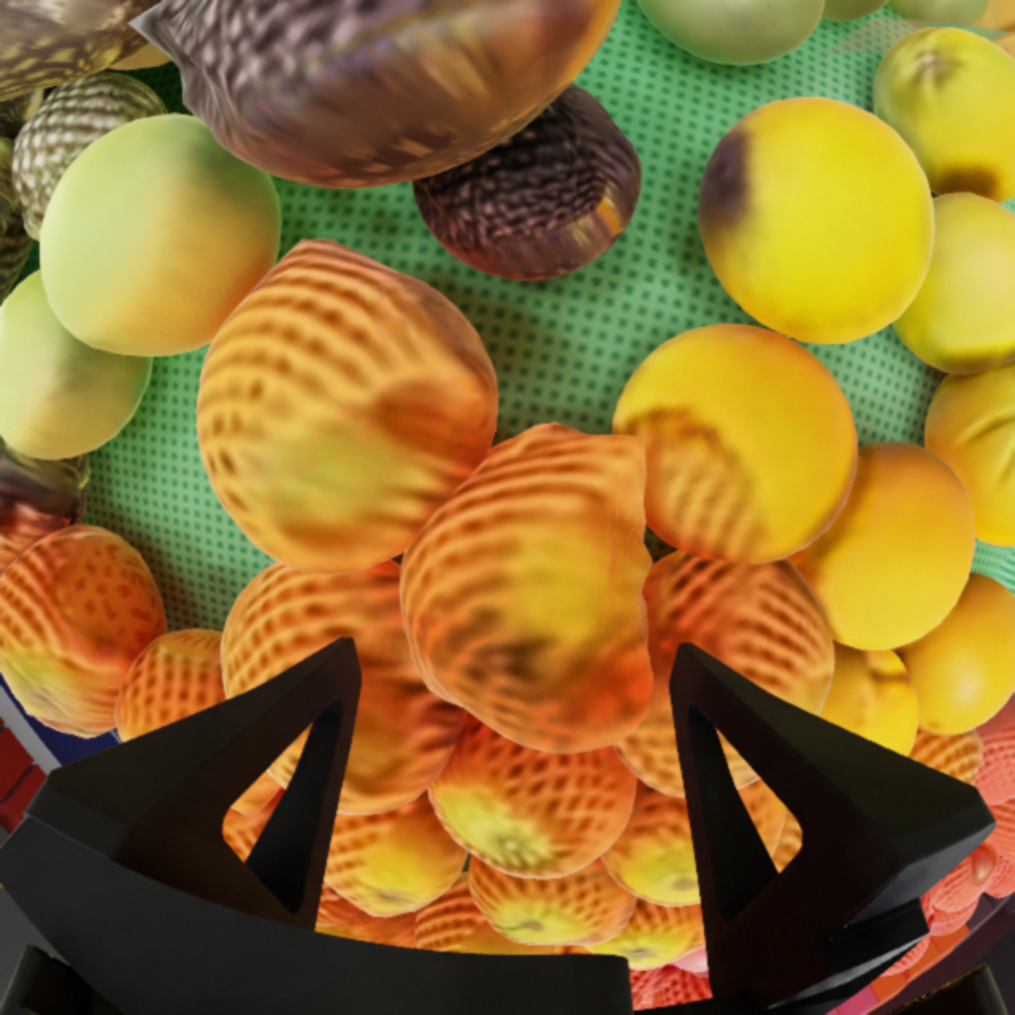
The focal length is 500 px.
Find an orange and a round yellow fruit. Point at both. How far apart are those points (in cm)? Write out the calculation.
Orange: at (565, 652), depth ≈ 10.6 cm
Round yellow fruit: at (819, 213), depth ≈ 9.0 cm
Gap in the image plane ≈ 12.0 cm
Depth gap = 10.6 − 9.0 = 1.6 cm
Total distance = √(gap in the image plane² + depth gap²) = √(12.0² + 1.6²) = 12.1 cm
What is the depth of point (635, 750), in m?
0.145
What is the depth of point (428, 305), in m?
0.101
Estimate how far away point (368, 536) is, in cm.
11.6
